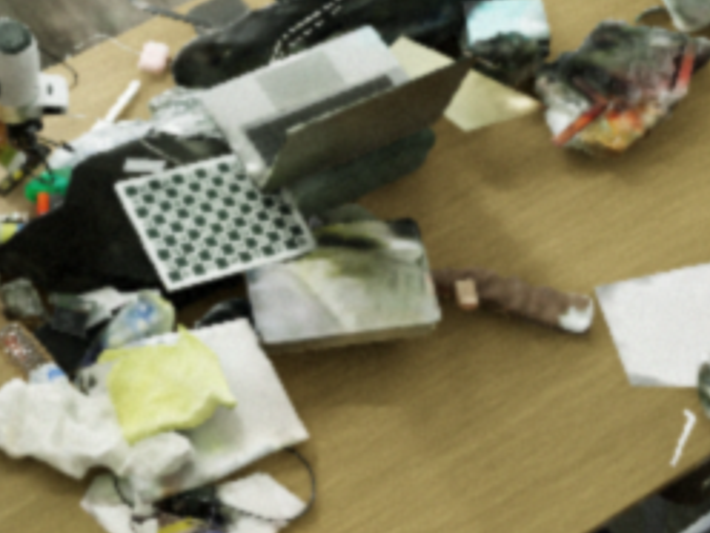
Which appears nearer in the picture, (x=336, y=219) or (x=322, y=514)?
(x=322, y=514)

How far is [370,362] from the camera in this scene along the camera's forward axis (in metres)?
2.790

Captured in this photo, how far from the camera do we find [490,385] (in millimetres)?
2791

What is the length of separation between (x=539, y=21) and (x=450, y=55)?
168mm

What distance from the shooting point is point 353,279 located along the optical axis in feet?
9.072

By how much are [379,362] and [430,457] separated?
0.182m

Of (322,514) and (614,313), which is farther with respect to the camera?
(614,313)

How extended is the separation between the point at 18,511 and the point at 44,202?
0.540 m

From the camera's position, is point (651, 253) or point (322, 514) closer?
point (322, 514)

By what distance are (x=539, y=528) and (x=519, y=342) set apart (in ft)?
1.070

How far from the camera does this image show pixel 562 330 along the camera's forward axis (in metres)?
2.845

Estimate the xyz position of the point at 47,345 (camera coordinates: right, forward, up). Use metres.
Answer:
(-0.494, 2.722, -0.127)

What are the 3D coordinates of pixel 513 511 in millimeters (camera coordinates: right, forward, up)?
(241, 2678, -376)

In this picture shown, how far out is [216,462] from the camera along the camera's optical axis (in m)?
2.634

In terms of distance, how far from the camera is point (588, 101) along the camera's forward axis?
3070mm

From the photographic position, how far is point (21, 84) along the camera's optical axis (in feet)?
8.641

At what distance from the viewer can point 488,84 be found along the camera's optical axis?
9.880ft
